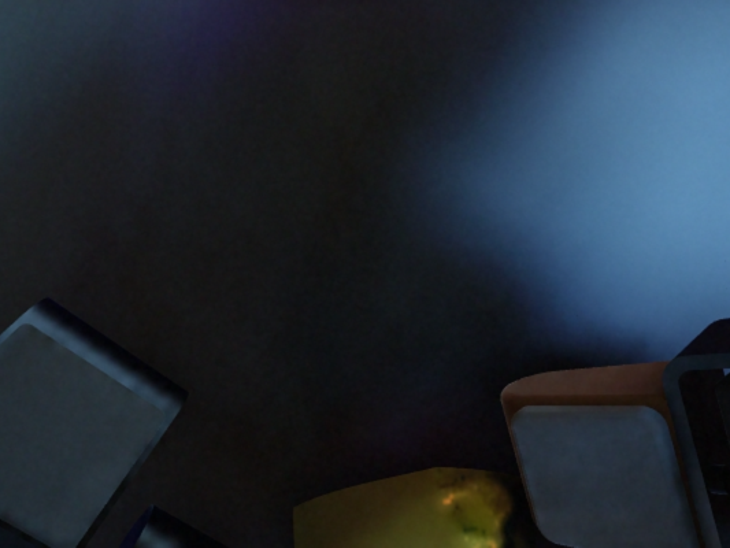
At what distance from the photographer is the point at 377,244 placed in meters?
0.125

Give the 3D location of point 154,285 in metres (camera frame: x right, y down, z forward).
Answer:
(-0.051, 0.003, 0.132)

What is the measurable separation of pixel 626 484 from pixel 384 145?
84 millimetres

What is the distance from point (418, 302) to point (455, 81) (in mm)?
51

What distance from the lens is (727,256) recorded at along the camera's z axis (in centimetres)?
11.5

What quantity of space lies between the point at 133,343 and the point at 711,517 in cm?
12.0

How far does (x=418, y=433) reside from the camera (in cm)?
12.3

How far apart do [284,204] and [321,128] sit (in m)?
0.020

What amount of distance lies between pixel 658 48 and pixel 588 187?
0.034 m

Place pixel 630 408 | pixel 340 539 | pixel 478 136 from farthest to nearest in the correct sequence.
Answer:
1. pixel 478 136
2. pixel 340 539
3. pixel 630 408

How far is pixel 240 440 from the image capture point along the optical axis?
12.9 centimetres

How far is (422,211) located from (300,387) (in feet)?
0.162

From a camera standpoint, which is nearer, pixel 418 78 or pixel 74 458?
pixel 74 458

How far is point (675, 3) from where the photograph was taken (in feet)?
0.386

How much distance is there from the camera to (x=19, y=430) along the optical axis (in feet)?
0.252

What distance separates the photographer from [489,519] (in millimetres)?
97

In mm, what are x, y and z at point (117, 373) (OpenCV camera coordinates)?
(-41, 16, 90)

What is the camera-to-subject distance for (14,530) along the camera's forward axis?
7.4cm

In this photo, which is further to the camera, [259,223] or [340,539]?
[259,223]

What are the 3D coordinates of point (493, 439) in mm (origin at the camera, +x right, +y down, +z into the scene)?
(29, 37, 121)

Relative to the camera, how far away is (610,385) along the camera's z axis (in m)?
0.085

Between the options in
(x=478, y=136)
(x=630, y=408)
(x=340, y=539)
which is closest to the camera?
(x=630, y=408)

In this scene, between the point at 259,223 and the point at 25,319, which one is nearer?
the point at 25,319
